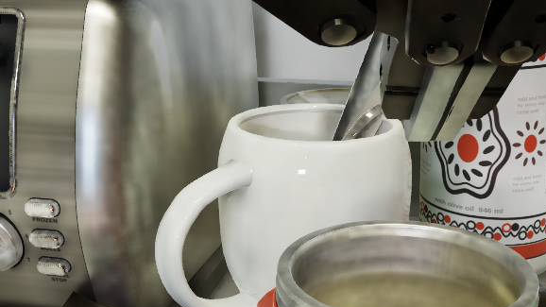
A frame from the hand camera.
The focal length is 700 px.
How far should you strafe to line up with the point at (x=534, y=124)?
1. 10.6 centimetres right 2. 10.6 centimetres left
Answer: 1.
In this wrist-cam shot, is the point at (x=66, y=60) on the left or the right side of the fingers?
1. left 2. right
Answer: 1.
Based on the hand-eye camera, up or down to aim at the point at (x=66, y=60)?
1. up 2. down
Answer: 1.
How far apart are the fingertips and the utensils at (x=366, y=120)?
1. 9.9 centimetres 2. 29.6 centimetres 3. 14.2 centimetres 4. 20.5 centimetres
Answer: 4.
